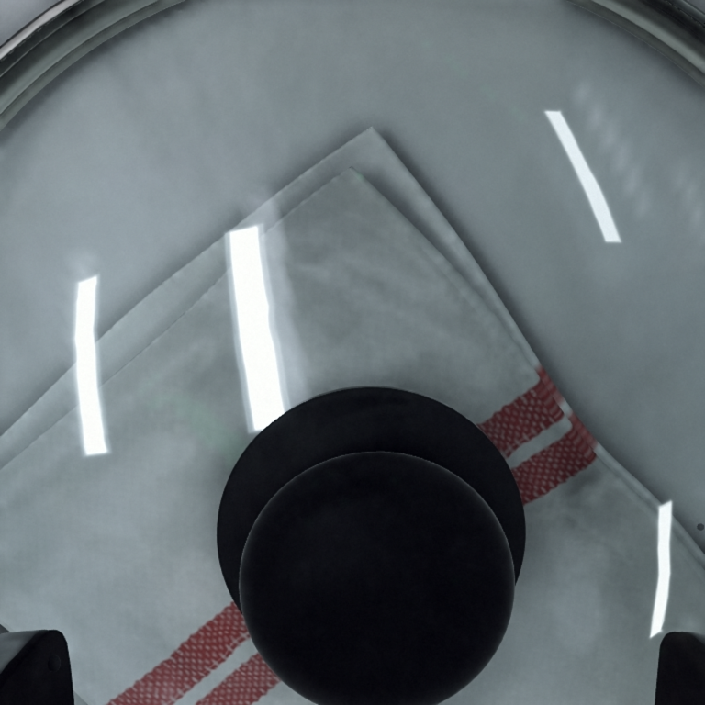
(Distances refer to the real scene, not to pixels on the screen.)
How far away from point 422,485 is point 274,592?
0.03 m

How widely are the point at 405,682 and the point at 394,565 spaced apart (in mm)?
20

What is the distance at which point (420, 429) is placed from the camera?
0.388 feet

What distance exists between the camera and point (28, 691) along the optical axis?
0.226ft

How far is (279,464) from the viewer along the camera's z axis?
11.9 cm

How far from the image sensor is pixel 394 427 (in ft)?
0.39

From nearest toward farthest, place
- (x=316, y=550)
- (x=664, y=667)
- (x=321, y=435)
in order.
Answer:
1. (x=664, y=667)
2. (x=316, y=550)
3. (x=321, y=435)

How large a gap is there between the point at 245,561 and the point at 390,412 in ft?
0.12

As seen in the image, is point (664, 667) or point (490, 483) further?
point (490, 483)

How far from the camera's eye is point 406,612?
98mm

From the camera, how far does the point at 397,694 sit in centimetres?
10.2

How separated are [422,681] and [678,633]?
0.04 m

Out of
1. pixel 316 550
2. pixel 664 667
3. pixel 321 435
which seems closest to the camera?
pixel 664 667

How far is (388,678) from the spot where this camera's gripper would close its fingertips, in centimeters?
1.7

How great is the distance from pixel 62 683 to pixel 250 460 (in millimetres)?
51

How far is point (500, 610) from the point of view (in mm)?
102

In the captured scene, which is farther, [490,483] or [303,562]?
[490,483]

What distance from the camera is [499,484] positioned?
0.12 m

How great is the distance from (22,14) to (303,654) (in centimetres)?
14.5

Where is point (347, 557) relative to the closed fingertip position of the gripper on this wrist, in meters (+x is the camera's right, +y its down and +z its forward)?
(-0.002, -0.010, 0.011)

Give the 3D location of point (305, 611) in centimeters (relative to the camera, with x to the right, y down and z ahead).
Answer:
(-0.7, 4.0, 9.9)

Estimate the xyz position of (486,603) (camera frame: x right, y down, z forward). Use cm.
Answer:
(2.1, 3.9, 10.0)

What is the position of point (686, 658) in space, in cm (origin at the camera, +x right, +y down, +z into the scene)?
(3.7, 3.4, 7.1)

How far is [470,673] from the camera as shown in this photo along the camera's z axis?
0.10 metres

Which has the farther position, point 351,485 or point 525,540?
point 525,540

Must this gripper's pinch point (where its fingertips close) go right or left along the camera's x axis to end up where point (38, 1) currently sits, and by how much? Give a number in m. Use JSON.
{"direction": "left", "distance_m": 0.070}
